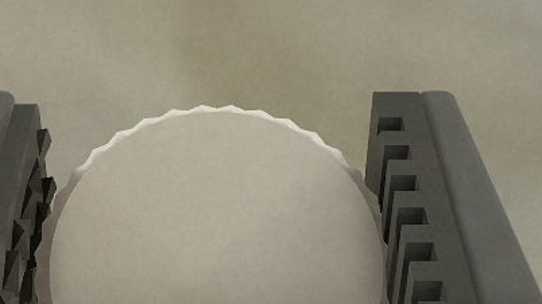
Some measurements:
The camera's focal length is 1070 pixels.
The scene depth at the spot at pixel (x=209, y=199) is 0.089m.
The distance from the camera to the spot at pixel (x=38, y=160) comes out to 0.092m.
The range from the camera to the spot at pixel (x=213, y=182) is 0.089m.
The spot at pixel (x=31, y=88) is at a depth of 0.232m.
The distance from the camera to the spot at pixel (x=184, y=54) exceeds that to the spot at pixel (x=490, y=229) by 0.110m.
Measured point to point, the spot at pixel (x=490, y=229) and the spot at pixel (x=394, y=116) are 0.015m apart.
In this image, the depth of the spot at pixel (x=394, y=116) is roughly 0.091m.
